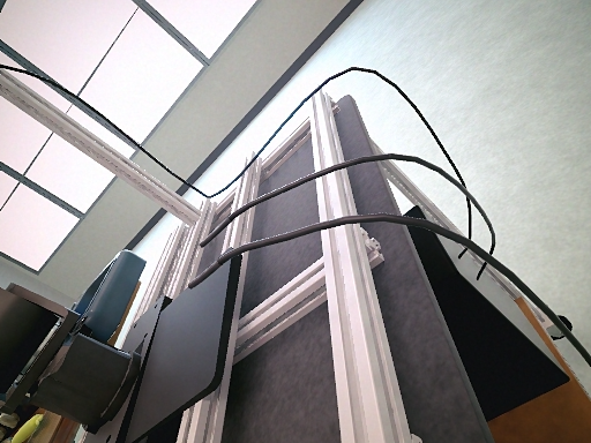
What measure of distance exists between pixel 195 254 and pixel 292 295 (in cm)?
25.9

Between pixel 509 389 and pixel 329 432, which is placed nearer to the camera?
pixel 329 432

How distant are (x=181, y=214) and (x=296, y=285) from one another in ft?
1.011

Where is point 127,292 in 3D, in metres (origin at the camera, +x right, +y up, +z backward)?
(-0.253, -0.107, -0.591)

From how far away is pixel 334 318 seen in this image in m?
0.200

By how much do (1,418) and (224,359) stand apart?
56.2 centimetres

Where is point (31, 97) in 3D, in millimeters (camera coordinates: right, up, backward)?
(-307, 145, -458)

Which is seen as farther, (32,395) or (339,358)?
(32,395)

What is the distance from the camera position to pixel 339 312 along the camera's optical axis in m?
0.202

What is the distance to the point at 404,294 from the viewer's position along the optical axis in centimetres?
23.0

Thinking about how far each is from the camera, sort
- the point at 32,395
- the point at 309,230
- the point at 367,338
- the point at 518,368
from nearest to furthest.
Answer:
1. the point at 367,338
2. the point at 309,230
3. the point at 32,395
4. the point at 518,368

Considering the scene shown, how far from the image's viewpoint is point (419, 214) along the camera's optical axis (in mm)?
559

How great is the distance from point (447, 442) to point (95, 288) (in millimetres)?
648

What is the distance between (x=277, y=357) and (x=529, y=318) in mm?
561

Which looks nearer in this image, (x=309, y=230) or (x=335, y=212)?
(x=309, y=230)

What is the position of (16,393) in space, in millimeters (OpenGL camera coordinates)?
(-207, -128, -291)

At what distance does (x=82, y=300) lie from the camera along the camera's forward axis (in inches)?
25.56

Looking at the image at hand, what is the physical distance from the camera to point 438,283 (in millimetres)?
459

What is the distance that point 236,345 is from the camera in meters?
0.311

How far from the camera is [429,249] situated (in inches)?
19.73

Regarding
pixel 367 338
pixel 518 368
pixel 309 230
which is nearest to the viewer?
pixel 367 338

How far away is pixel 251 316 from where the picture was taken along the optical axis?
0.311 m
